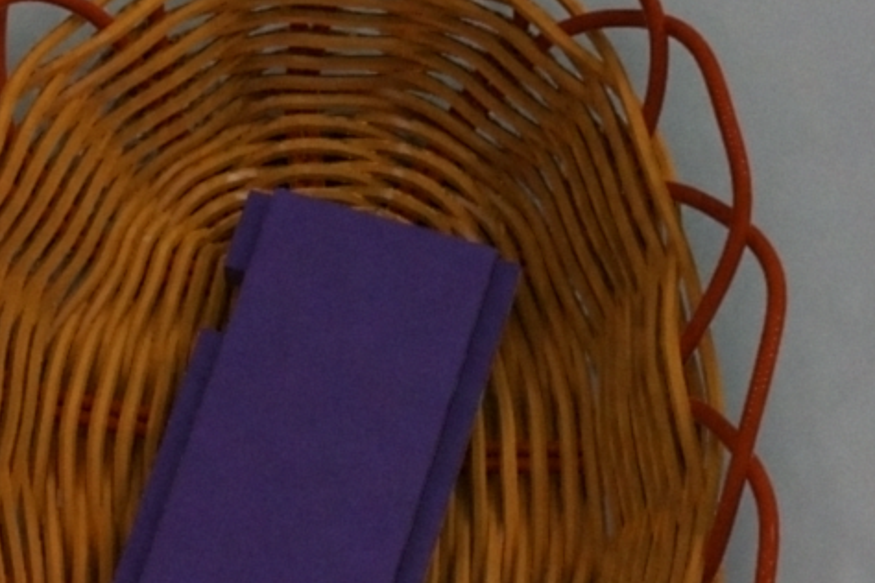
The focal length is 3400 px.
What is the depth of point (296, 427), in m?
0.456
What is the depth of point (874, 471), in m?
0.472
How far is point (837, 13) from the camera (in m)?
0.499
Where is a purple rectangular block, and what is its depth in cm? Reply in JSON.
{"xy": [275, 408], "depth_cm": 45.7}
